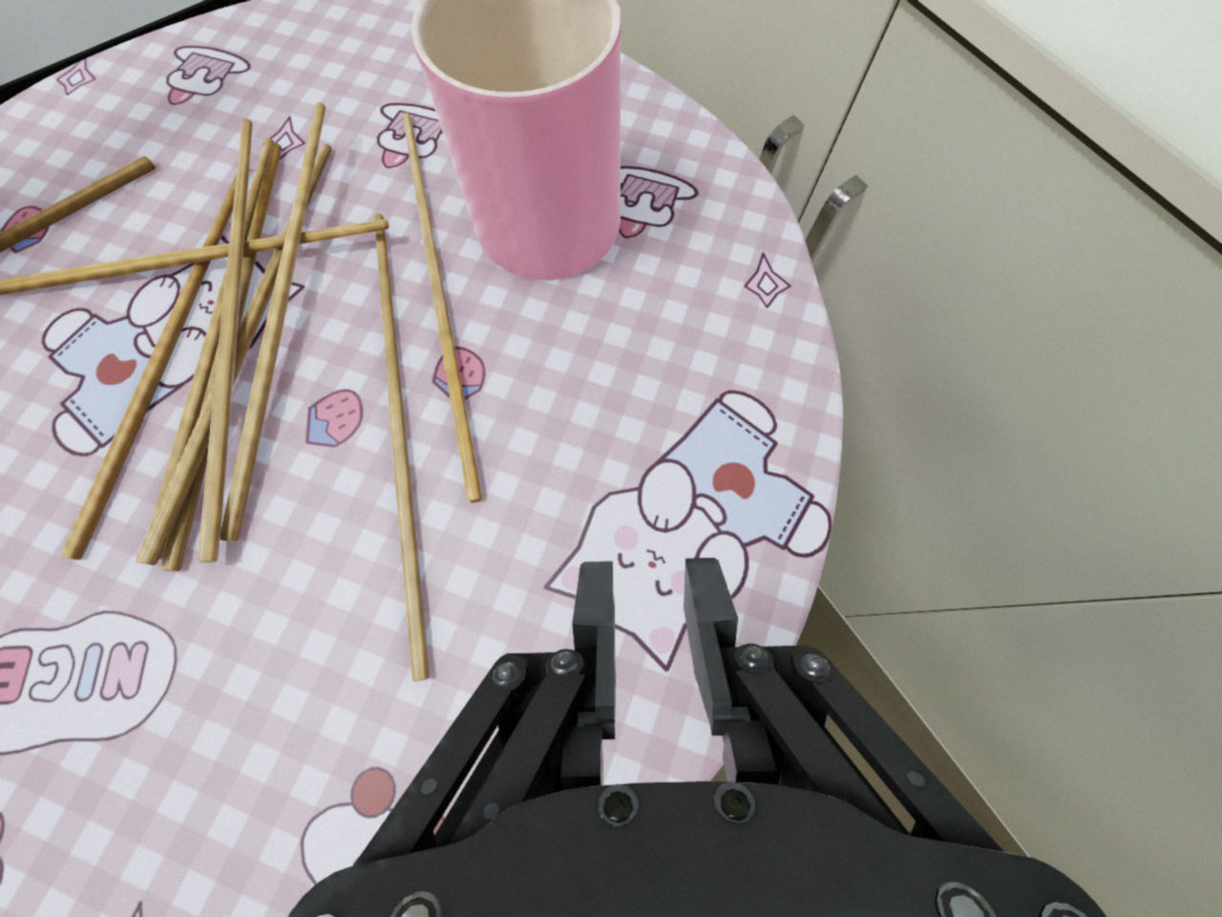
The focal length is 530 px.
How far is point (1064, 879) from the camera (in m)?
0.060
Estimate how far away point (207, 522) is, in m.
0.248
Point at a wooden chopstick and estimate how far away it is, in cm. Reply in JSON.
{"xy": [443, 317], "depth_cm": 29.1}
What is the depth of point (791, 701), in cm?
8.7
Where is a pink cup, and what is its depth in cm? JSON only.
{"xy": [528, 117], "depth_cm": 20.9}
